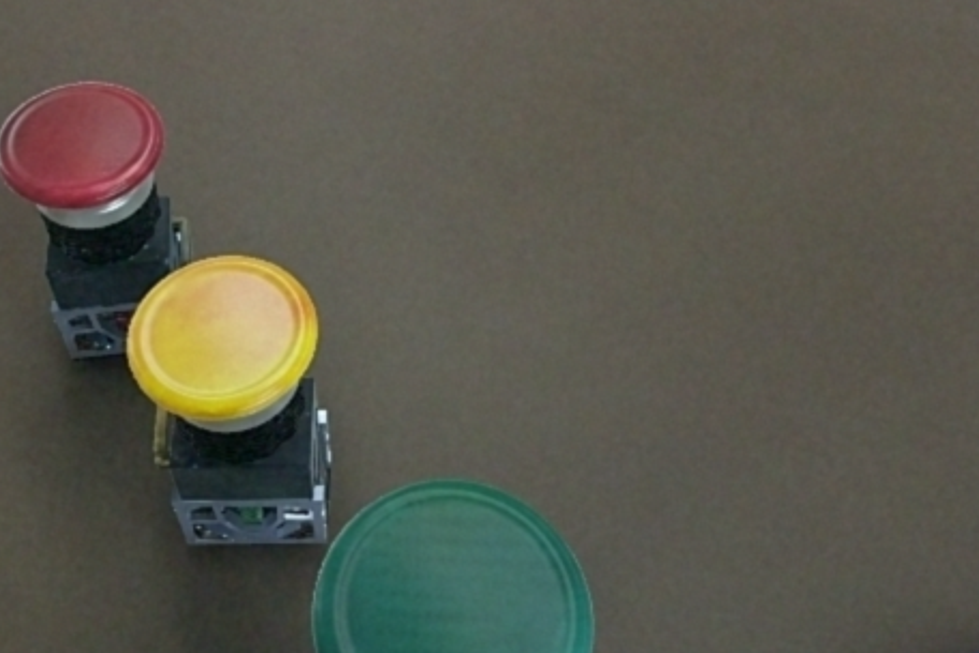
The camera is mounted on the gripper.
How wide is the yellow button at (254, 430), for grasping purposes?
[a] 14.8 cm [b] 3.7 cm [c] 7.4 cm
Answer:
b
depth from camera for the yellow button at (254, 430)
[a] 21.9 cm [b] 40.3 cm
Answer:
a
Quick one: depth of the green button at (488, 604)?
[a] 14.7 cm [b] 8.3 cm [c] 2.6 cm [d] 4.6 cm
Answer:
a
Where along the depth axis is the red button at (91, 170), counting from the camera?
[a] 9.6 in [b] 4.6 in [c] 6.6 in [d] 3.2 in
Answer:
a
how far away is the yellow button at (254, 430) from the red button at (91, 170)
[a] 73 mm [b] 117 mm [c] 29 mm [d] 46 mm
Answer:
a
